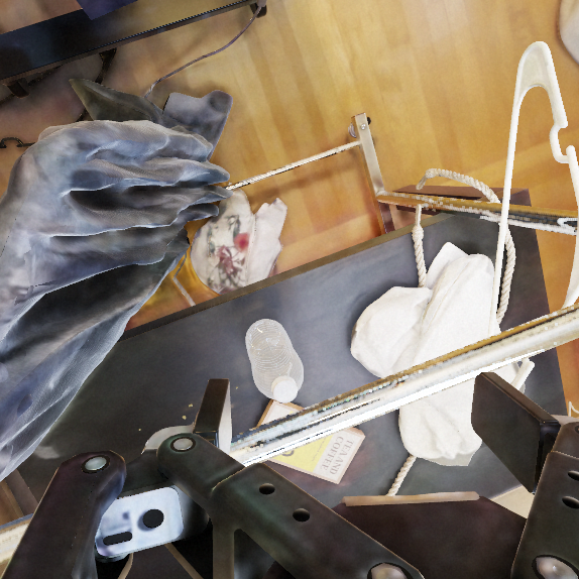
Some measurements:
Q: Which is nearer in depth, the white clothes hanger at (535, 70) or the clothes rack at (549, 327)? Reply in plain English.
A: In this photo, of the white clothes hanger at (535, 70) and the clothes rack at (549, 327), the one closer to the camera is the clothes rack.
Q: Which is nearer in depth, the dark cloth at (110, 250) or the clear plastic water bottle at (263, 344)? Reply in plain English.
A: In this photo, of the dark cloth at (110, 250) and the clear plastic water bottle at (263, 344), the one closer to the camera is the dark cloth.
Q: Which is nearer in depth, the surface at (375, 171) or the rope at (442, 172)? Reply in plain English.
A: In this photo, of the surface at (375, 171) and the rope at (442, 172), the one closer to the camera is the rope at (442, 172).
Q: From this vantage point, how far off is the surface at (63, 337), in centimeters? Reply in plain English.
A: The z-distance from the camera to the surface at (63, 337) is 40.1 centimeters.
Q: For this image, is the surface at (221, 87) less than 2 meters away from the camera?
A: yes
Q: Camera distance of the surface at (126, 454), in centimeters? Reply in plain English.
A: The surface at (126, 454) lies at roughly 70.4 centimeters from the camera.
